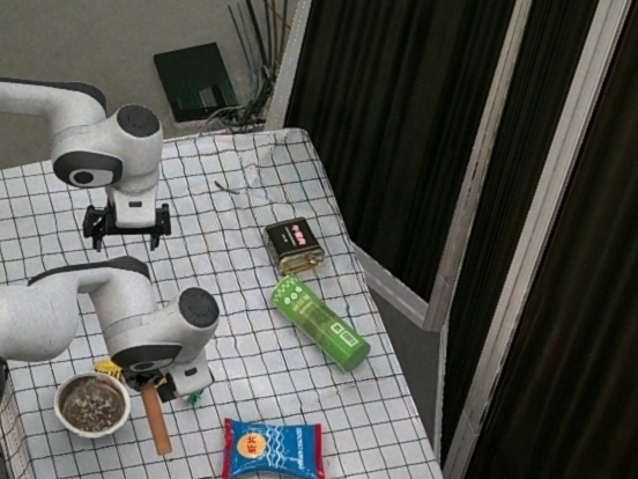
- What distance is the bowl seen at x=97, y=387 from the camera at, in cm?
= 412
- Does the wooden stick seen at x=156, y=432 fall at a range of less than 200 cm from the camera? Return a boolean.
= false
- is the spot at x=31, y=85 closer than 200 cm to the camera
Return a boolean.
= false
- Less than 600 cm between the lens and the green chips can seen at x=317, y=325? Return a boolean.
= true
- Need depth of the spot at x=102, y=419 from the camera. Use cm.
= 410
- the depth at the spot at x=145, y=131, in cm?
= 369
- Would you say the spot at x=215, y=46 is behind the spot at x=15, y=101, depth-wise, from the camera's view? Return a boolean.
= true
